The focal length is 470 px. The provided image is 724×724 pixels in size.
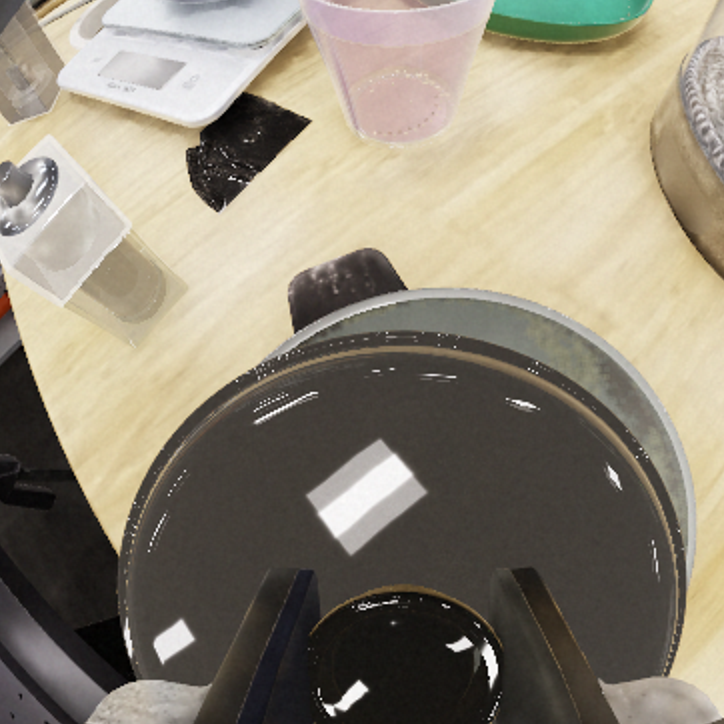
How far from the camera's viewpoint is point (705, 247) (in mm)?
161

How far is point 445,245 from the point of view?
7.10 inches

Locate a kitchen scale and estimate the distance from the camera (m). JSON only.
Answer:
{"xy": [187, 71], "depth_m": 0.200}

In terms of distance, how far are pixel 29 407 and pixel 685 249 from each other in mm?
1358

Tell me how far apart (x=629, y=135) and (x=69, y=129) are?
320 mm

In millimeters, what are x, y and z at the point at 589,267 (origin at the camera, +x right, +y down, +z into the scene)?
(92, -37, 172)

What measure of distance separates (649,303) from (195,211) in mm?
202

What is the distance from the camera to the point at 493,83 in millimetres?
201

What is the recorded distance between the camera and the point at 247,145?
0.665ft

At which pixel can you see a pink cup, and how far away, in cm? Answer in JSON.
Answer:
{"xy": [423, 19], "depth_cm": 11.3}

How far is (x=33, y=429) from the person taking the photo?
101.9cm

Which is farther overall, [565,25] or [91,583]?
[91,583]

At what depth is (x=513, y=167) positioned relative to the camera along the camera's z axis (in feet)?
0.613

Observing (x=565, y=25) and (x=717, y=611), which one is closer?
(x=717, y=611)

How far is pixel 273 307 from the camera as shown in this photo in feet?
0.593

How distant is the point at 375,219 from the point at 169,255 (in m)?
0.092

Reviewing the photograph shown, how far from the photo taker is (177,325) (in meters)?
0.183

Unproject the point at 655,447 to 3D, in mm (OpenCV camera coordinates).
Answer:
(73, 24, 102)

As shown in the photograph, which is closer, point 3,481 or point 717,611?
point 717,611
